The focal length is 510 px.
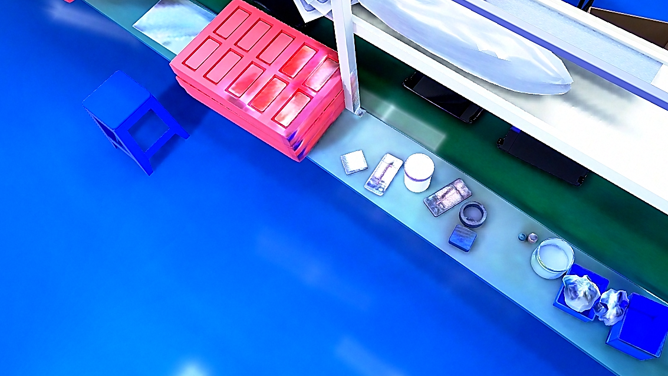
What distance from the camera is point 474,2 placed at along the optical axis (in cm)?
124.6

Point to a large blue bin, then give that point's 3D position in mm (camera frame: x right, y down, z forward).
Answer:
[640,319], at (1022, 436, 1694)

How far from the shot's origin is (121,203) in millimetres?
2975

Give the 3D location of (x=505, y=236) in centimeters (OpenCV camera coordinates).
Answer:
(62.5, 17.8, 185.9)

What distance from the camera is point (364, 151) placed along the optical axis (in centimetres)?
206.1

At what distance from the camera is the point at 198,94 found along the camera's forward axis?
6.938 ft

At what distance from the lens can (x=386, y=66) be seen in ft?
7.30

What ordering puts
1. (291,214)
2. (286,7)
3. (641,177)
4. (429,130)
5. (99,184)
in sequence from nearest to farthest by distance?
1. (641,177)
2. (429,130)
3. (286,7)
4. (291,214)
5. (99,184)

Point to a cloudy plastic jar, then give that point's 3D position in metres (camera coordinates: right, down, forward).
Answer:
(550, 260), at (0.757, 0.251, 1.780)

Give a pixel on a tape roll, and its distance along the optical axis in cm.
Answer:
(473,216), 189.4 cm

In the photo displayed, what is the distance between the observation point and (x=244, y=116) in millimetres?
1989

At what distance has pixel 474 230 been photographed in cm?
188.1

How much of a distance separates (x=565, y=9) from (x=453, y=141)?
618mm

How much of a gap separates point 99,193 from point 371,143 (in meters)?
1.80

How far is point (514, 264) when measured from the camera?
1815 millimetres

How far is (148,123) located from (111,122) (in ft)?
1.73

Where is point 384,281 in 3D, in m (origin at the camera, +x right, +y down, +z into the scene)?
(0.262, 0.481, 2.639)

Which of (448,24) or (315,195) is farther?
(315,195)

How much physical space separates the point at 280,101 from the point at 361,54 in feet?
1.71

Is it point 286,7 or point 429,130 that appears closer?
point 429,130
